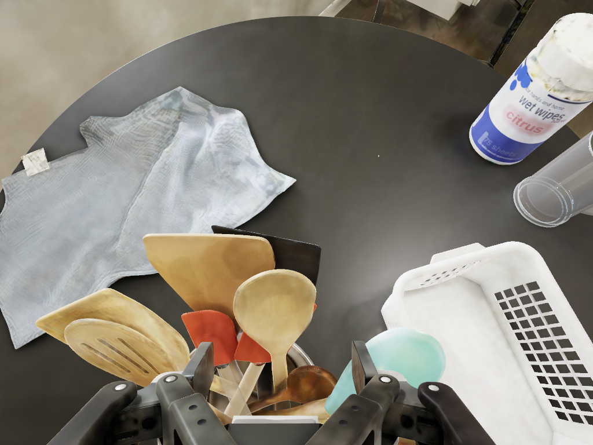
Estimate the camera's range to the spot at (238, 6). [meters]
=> 1.194
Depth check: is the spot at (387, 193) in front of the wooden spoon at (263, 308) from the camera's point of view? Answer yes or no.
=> No.
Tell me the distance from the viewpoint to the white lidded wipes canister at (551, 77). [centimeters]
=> 43.4
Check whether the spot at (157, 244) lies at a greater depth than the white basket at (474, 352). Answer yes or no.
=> No.
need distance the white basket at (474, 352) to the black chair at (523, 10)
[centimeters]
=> 105.4
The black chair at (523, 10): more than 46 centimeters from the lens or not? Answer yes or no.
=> Yes.
